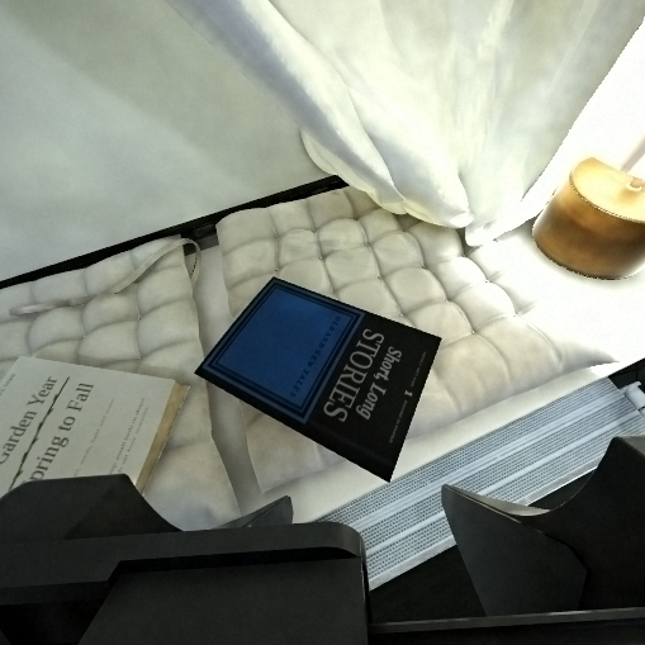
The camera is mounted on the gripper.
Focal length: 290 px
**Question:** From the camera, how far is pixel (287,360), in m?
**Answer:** 0.303m.

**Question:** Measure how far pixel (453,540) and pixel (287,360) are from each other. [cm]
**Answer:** 40.7cm.

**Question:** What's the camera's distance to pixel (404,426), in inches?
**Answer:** 10.0in.

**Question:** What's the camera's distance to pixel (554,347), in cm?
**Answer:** 31.4cm.

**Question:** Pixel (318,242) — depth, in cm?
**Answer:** 44.3cm.

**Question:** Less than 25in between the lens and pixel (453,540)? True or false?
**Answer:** True.

